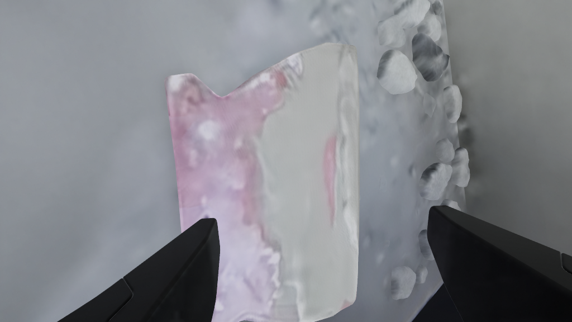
Looking at the spot at pixel x=138, y=283 and the spot at pixel x=561, y=148, the camera sits closer to the spot at pixel x=138, y=283.
Measured from the camera, the spot at pixel x=248, y=302 is 0.217 metres away.
Of the spot at pixel x=261, y=240 and the spot at pixel x=451, y=122, the one nearer the lens is the spot at pixel x=261, y=240.
